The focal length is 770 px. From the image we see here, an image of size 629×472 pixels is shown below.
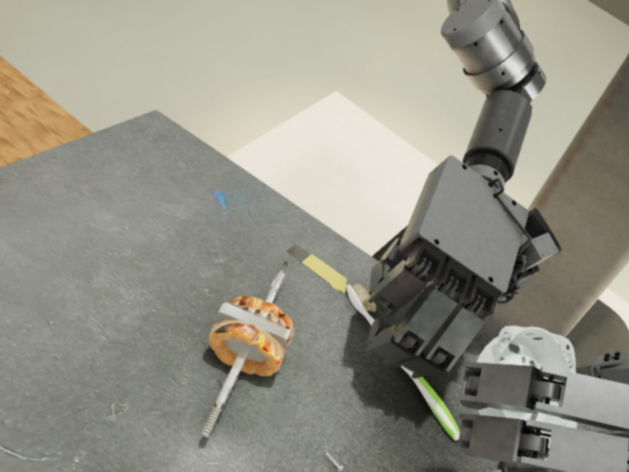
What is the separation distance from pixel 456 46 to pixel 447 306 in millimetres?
284

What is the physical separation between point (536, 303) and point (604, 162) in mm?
245

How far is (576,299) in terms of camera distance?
100.1 cm

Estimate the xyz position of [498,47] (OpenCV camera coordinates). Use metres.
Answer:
(0.183, -0.187, 0.758)

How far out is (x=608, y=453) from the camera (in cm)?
42.6

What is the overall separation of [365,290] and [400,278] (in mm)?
160

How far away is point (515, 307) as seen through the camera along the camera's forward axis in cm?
107.4

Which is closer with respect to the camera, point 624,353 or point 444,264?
point 444,264

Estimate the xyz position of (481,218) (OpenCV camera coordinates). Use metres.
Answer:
(0.149, -0.016, 0.681)

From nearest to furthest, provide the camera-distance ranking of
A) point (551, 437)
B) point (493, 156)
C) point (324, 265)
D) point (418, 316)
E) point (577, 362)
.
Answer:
point (551, 437) → point (418, 316) → point (493, 156) → point (324, 265) → point (577, 362)

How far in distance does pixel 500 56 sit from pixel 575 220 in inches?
10.91

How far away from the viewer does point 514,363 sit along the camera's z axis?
0.551 meters

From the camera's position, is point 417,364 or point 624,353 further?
point 624,353

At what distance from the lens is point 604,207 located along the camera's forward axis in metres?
0.908

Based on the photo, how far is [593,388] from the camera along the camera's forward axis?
1.428 ft

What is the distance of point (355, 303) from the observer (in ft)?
2.612

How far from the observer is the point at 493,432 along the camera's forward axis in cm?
46.5
